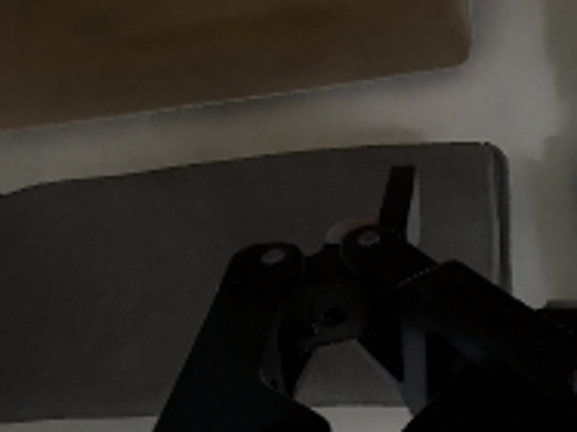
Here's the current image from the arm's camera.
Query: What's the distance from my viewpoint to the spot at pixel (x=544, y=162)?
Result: 41 cm.
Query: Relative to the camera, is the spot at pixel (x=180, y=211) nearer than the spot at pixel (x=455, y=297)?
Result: No.
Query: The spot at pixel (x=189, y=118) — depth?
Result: 60 cm.
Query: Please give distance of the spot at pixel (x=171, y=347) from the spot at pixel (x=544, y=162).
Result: 30 cm.
